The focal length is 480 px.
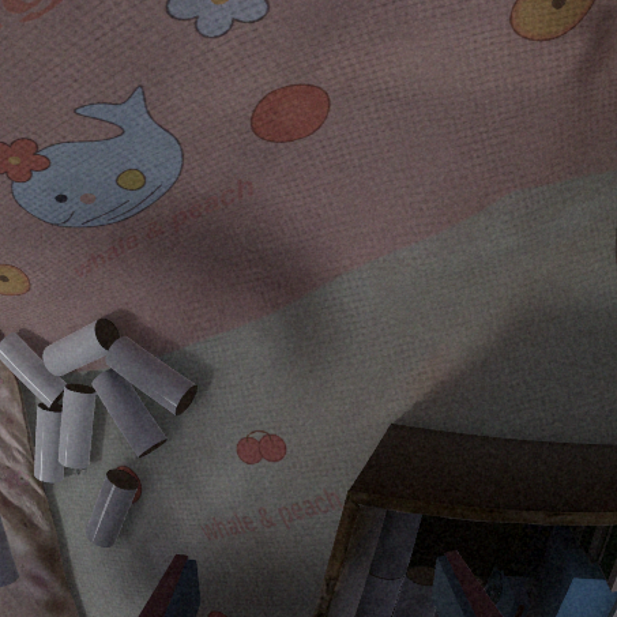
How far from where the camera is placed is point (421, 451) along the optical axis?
0.38 metres

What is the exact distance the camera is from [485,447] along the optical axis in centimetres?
40.1

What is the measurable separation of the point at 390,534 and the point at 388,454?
0.360 feet

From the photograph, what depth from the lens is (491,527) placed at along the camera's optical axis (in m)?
0.43

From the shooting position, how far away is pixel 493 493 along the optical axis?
290 mm

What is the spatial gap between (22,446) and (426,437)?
0.52 meters

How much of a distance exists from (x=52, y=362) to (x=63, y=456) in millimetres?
120

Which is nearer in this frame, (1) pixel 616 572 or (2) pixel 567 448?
(1) pixel 616 572

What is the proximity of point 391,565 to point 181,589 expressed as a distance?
1.146 feet

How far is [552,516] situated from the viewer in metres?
0.25

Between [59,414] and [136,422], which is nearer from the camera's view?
[136,422]

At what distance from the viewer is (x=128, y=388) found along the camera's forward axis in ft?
1.72

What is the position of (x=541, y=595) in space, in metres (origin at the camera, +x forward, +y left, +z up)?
(0.346, -0.201, -0.264)

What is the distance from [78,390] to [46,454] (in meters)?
0.10

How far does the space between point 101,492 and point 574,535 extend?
49.9 centimetres

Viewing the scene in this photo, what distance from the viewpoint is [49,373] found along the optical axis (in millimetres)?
550

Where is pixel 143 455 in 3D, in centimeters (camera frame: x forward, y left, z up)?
(52.4, 18.7, -17.5)

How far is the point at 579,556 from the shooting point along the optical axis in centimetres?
31.7

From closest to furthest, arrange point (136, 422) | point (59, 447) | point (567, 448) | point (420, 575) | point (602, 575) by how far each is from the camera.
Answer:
point (602, 575)
point (567, 448)
point (420, 575)
point (136, 422)
point (59, 447)

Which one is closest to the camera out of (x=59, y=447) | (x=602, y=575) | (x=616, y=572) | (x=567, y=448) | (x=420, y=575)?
(x=616, y=572)

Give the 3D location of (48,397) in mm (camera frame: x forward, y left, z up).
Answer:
(540, 320, -121)

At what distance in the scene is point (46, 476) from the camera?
0.55 metres

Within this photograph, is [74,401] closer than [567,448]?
No
